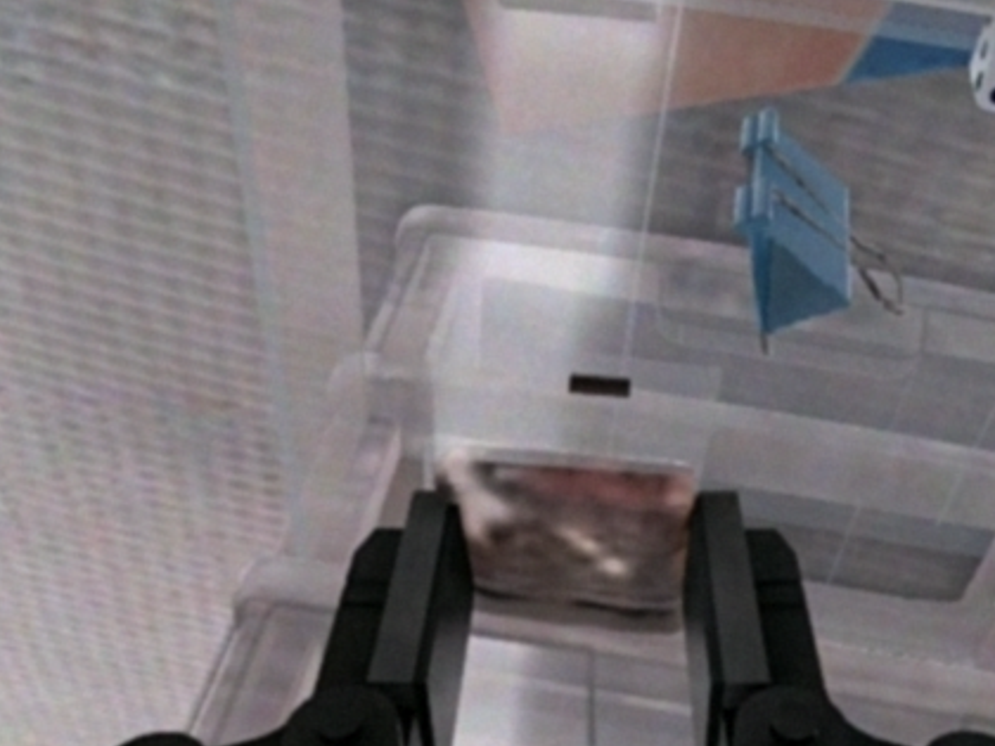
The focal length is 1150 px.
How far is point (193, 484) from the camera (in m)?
0.412
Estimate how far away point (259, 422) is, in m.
0.384
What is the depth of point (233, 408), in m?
0.380
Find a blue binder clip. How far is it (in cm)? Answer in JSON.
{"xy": [806, 252], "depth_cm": 18.4}
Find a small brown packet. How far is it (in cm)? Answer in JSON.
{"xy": [538, 510], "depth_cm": 15.0}
